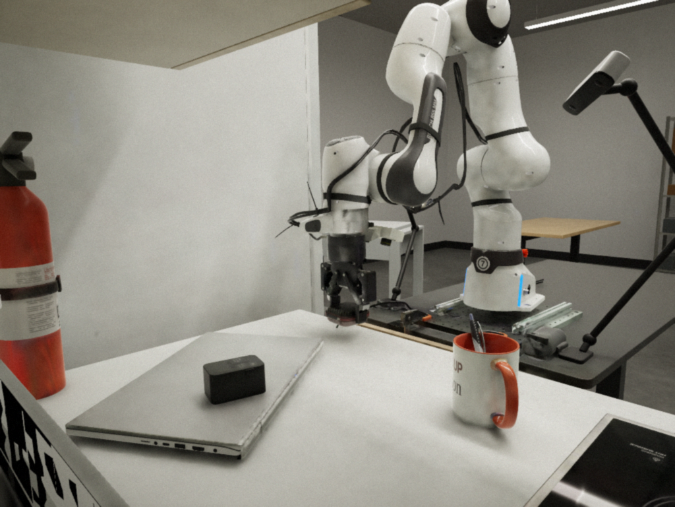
the silver laptop at (x=182, y=406) camera distance - 24.3 inches
the spot at pixel (x=453, y=185) → the silver laptop at (x=182, y=406) length - 27.9 inches
depth order the white mug at (x=476, y=401) vs the spot at pixel (x=490, y=81) - farther - the spot at pixel (x=490, y=81)
